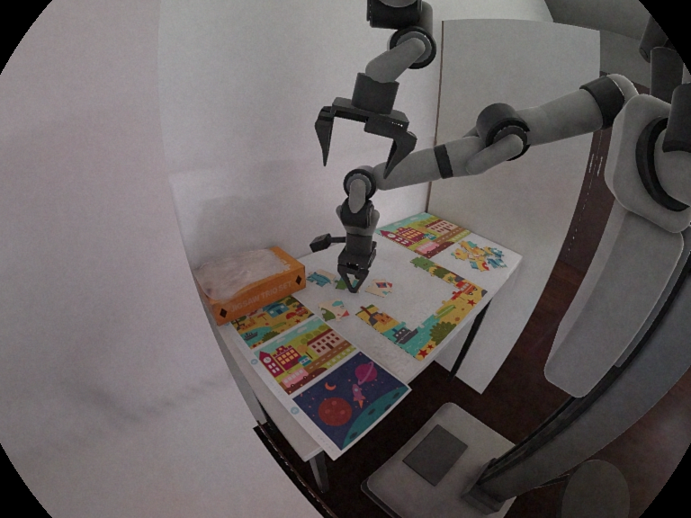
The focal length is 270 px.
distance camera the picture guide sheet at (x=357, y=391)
approximately 39.9 centimeters
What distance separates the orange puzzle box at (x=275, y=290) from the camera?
approximately 57.1 centimeters
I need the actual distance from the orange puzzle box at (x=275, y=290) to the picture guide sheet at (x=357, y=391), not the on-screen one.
approximately 28.2 centimeters
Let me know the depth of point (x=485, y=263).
approximately 74.3 centimeters
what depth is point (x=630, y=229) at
approximately 17.6 centimeters
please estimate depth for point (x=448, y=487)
approximately 60.1 centimeters
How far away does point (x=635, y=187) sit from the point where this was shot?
approximately 15.0 centimeters
